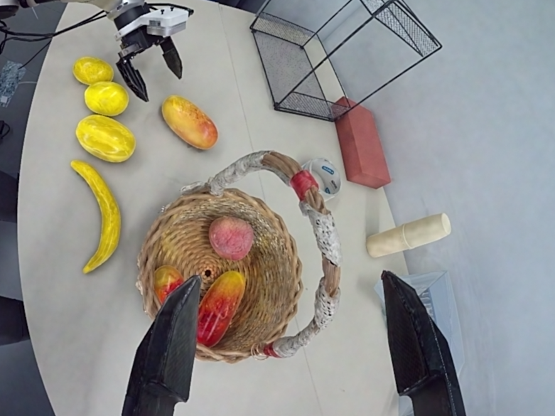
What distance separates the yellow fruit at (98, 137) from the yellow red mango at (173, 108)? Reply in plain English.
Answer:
I get 5.0 inches.
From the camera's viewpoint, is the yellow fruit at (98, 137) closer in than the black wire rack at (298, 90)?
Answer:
yes
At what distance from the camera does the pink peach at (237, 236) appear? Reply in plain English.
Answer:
13.5 inches.
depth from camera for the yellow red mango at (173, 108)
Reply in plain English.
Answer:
Maybe 15.2 inches.
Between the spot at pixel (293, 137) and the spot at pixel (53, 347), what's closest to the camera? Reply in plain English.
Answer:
The spot at pixel (53, 347) is nearer.
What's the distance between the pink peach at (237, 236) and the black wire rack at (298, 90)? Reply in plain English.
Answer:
They're about 18.1 inches apart.
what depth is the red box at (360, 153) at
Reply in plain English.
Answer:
It's about 24.1 inches away.
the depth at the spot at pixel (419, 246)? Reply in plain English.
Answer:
Estimated at 26.1 inches.
